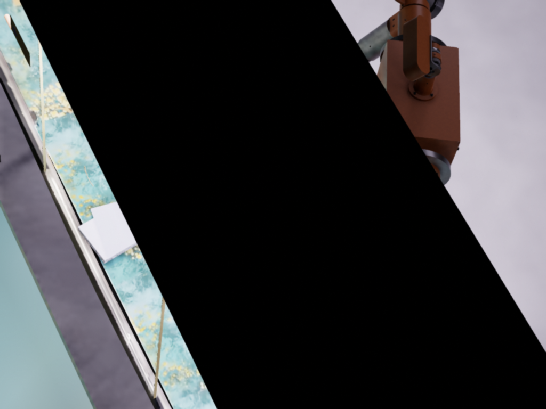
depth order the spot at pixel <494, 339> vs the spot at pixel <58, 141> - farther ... the spot at pixel <58, 141>
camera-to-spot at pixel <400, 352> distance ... 2.3 m
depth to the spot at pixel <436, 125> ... 3.2 m
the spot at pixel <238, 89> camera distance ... 2.6 m
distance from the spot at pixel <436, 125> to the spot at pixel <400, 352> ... 1.0 m
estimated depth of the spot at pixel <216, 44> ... 2.6 m
